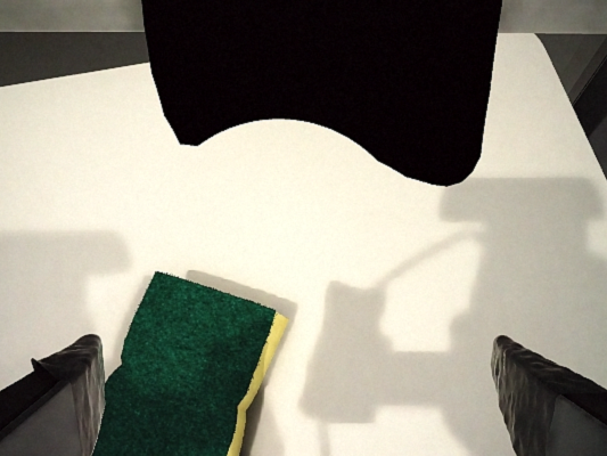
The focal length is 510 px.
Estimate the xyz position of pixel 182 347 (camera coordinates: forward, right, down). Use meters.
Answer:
(0.249, -0.060, 0.059)

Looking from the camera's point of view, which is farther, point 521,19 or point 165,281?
point 165,281

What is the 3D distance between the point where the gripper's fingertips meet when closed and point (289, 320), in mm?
167

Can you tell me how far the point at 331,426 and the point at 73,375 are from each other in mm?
191

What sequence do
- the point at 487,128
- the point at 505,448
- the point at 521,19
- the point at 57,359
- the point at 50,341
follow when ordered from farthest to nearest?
1. the point at 487,128
2. the point at 50,341
3. the point at 505,448
4. the point at 57,359
5. the point at 521,19

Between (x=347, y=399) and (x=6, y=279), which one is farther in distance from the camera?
(x=6, y=279)

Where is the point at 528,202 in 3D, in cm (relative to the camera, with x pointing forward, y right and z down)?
(30.9, 13.3, -1.5)

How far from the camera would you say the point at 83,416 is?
3.87 inches

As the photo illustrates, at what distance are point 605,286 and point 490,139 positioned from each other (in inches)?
4.23

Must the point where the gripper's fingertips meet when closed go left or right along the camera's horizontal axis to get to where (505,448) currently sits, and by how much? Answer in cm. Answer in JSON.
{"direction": "right", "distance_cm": 9.9}

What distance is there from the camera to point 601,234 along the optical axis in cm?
29.9

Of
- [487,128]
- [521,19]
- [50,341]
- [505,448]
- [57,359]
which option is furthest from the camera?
[487,128]

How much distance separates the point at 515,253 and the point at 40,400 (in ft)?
0.88

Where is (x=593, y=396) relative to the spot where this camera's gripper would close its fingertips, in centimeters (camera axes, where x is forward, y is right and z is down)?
(-2.6, 5.2, -0.3)

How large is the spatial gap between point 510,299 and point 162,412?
0.631ft

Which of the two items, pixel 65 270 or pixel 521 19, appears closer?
pixel 521 19

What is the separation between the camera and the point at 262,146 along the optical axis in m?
0.33

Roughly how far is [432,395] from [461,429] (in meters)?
0.02

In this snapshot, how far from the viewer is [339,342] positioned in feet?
0.91

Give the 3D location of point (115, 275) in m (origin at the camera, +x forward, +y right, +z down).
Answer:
(0.299, -0.112, 0.028)

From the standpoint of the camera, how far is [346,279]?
0.961 feet

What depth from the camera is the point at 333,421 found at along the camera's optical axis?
0.26m

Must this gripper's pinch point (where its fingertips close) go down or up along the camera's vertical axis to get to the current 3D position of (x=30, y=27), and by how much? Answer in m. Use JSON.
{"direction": "up", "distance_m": 0.041}

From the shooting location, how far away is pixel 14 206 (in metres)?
0.32

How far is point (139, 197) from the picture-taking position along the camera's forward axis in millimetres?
320

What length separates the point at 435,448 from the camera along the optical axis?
0.839 feet

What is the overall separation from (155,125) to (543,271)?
25.7cm
